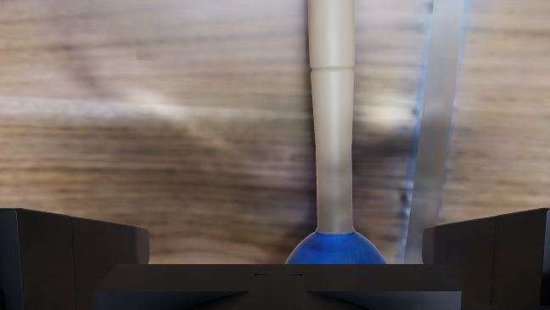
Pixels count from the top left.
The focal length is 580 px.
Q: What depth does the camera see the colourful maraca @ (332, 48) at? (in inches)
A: Measured from the camera, the colourful maraca @ (332, 48) is 9.3 inches away.
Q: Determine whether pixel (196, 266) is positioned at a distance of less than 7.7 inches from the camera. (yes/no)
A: Yes.
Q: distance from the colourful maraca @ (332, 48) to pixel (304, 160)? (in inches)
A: A straight line from the colourful maraca @ (332, 48) to pixel (304, 160) would be 2.3 inches long.
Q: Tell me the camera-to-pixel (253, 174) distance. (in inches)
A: Pixel (253, 174) lies at roughly 10.8 inches from the camera.
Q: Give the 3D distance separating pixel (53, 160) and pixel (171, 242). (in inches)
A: Measured point to point, pixel (53, 160) and pixel (171, 242) are 2.6 inches apart.
